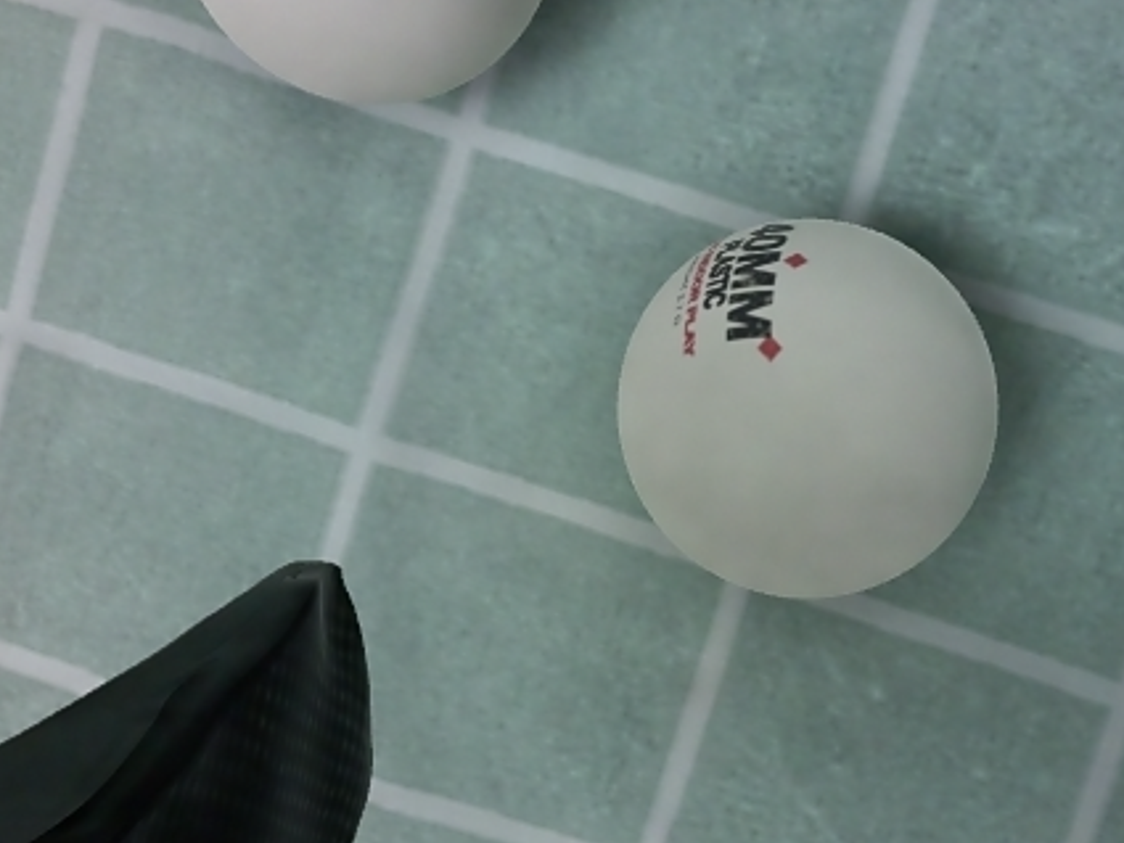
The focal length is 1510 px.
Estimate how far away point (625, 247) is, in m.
0.18
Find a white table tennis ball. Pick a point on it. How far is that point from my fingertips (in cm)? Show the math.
Where the fingertips would meet: at (794, 665), depth ≈ 11.9 cm
White table tennis ball: at (784, 421), depth ≈ 14.1 cm
Forward = object depth - fingertip depth = 14.1 - 11.9 = 2.2 cm
Right of the fingertips ≈ 0.0 cm
Down from the fingertips ≈ -1.9 cm
Distance = √(forward² + right² + down²) = √(2.2² + 0.0² + (-1.9)²) = 2.9 cm
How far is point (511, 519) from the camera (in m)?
0.18
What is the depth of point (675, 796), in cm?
18.4
